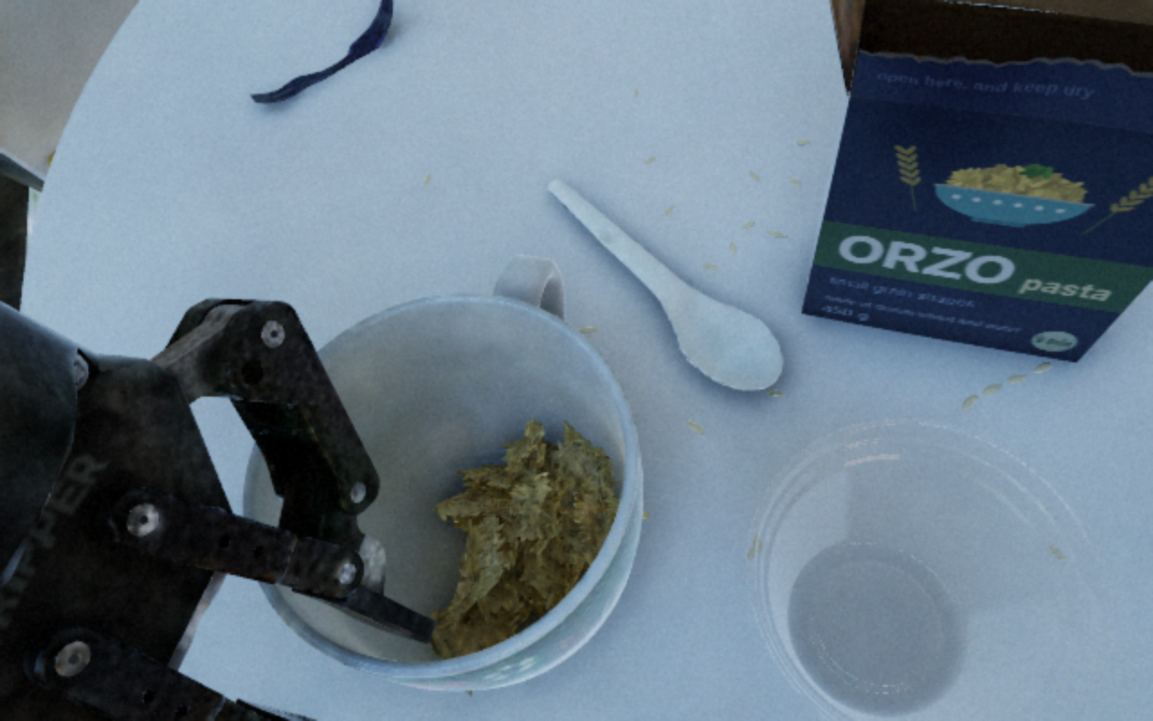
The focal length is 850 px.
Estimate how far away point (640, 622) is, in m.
0.31
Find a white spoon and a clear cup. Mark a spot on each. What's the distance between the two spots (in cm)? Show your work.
White spoon: pixel (701, 332), depth ≈ 35.8 cm
Clear cup: pixel (997, 601), depth ≈ 27.4 cm
Difference in the image plane ≈ 12.3 cm
Depth difference = 35.8 - 27.4 = 8.4 cm
Total distance = √(difference in the image plane² + depth difference²) = √(12.3² + 8.4²) = 14.9 cm
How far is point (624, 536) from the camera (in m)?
0.24
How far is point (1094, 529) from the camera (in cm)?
30.5
